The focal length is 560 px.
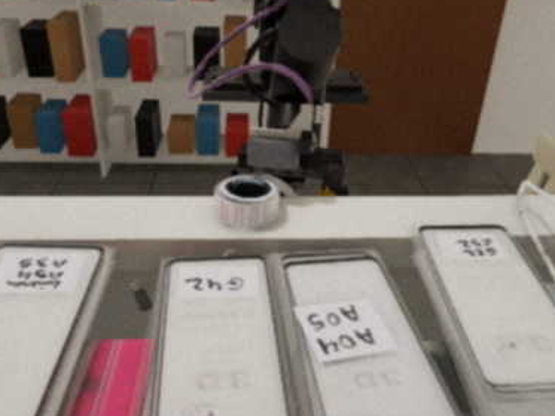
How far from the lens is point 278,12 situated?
0.560 metres

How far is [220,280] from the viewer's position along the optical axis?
1.302 ft

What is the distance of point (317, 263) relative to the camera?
0.418 meters

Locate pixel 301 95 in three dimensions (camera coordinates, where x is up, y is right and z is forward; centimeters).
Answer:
(11.0, 2.4, 55.3)

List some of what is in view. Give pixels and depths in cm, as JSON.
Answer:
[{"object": "white price label roll", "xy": [237, 199], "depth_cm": 44.2}, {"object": "pack", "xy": [354, 308], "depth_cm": 37.5}]

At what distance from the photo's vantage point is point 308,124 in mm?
469

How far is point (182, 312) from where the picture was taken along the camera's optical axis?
0.368 meters

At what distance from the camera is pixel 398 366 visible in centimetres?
33.3

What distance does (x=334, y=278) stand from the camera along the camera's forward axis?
403 mm

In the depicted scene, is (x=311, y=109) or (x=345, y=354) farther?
(x=311, y=109)

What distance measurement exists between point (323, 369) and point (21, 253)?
8.61 inches

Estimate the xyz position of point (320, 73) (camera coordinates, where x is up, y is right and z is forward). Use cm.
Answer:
(12.1, 3.9, 50.8)

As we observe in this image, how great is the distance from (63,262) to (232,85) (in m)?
0.383

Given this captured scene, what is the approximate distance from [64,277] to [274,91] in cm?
28.7

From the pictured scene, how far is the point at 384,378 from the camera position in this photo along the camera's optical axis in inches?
12.80

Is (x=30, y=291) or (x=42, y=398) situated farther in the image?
(x=30, y=291)

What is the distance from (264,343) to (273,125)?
26.3cm

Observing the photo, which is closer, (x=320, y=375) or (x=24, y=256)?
(x=320, y=375)
